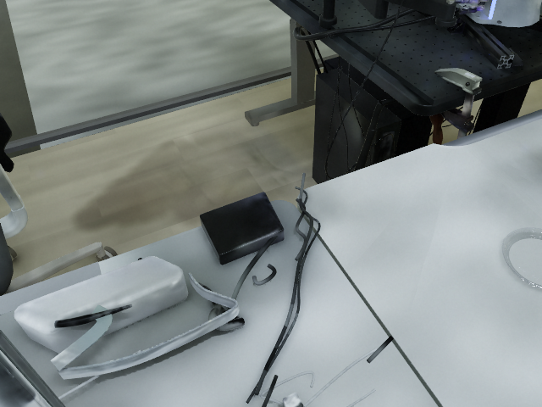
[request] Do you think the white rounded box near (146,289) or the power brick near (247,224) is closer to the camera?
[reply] The white rounded box
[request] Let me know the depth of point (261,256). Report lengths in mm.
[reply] About 766 mm
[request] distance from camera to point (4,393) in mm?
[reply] About 263 mm
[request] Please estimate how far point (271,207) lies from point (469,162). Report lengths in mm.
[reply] About 402 mm
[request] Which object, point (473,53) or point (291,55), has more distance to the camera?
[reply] Point (291,55)
